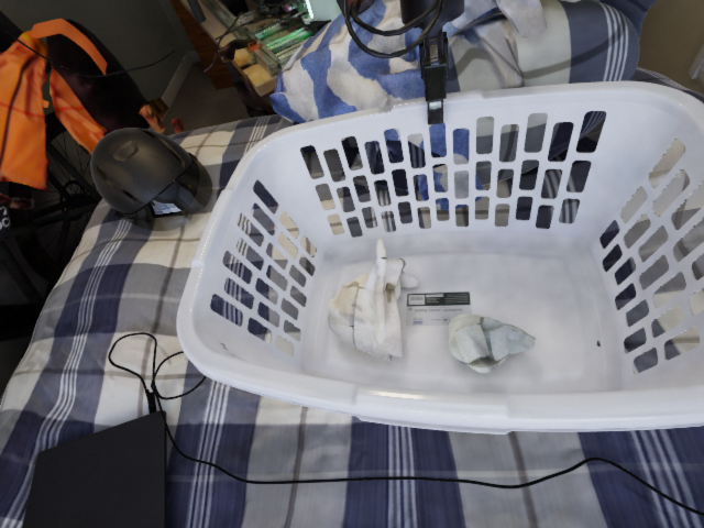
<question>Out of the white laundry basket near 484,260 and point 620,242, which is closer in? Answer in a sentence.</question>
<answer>Of the white laundry basket near 484,260 and point 620,242, the shallower in depth is point 620,242.</answer>
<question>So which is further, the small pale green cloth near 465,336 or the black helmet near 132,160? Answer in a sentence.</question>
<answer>Of the small pale green cloth near 465,336 and the black helmet near 132,160, the camera is farther from the black helmet.</answer>
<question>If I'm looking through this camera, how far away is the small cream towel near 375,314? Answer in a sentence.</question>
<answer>The small cream towel near 375,314 is at a depth of 55.9 cm.</answer>
